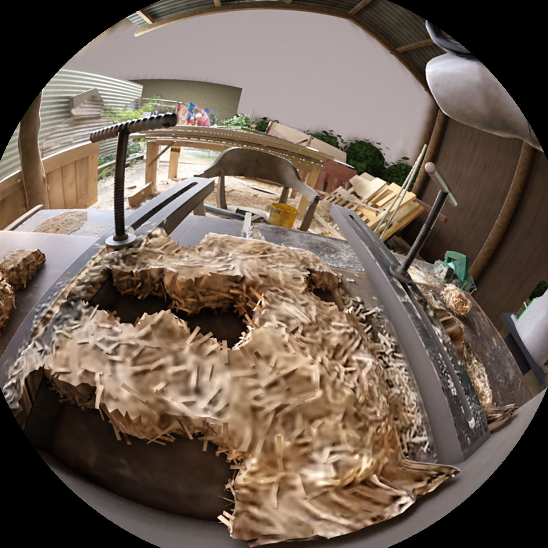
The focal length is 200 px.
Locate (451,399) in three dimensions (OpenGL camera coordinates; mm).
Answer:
(130, -92, -89)

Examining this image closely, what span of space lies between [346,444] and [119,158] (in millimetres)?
228

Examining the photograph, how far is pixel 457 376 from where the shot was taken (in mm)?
106

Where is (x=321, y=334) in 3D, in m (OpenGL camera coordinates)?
(0.027, -0.035, -0.112)

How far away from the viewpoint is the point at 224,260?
14.5 cm

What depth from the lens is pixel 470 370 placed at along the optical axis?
12.1 cm

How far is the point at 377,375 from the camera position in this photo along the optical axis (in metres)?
0.100

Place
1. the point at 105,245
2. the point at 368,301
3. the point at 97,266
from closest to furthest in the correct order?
1. the point at 97,266
2. the point at 105,245
3. the point at 368,301

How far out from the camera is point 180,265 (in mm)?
127

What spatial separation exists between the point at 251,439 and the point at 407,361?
15.5 centimetres

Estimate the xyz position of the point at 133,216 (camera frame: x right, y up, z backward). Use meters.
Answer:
(-0.160, 0.066, -0.188)

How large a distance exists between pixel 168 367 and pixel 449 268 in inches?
32.04

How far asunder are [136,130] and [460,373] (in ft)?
1.058

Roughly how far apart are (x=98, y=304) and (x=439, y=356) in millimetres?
265

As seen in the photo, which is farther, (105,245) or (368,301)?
(368,301)

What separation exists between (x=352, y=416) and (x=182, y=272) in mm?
123

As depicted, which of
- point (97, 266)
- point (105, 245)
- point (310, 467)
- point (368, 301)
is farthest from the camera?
point (368, 301)

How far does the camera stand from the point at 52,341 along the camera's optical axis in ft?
0.188

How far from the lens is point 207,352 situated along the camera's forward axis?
0.081 m

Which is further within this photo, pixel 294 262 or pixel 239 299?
pixel 294 262

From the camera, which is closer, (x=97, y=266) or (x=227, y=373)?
(x=227, y=373)

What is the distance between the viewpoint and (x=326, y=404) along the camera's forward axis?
73mm

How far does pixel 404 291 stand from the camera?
188 millimetres
